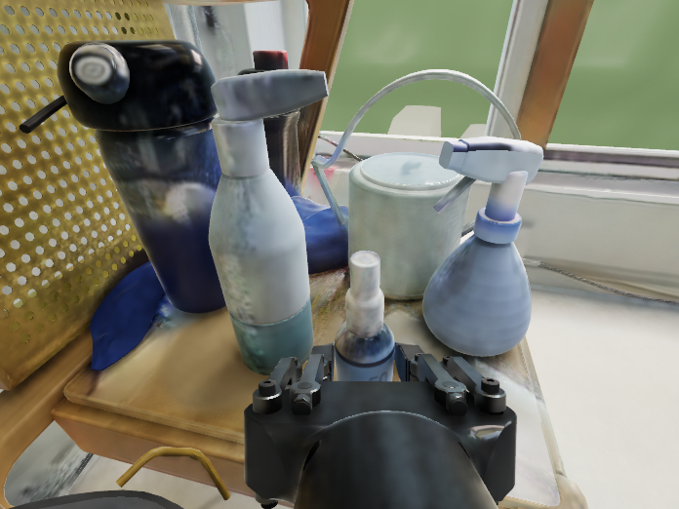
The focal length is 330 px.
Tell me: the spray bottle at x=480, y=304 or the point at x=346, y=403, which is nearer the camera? The point at x=346, y=403.
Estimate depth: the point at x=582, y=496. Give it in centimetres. It's about 20.2 centimetres away.
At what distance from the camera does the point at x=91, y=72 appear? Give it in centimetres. The camera is 20.2 centimetres from the point at x=91, y=72.
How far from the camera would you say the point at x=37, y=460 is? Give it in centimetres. That's 51.4 centimetres.
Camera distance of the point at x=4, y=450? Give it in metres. I'd estimate 0.240 metres.
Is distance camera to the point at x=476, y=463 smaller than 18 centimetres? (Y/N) Y.
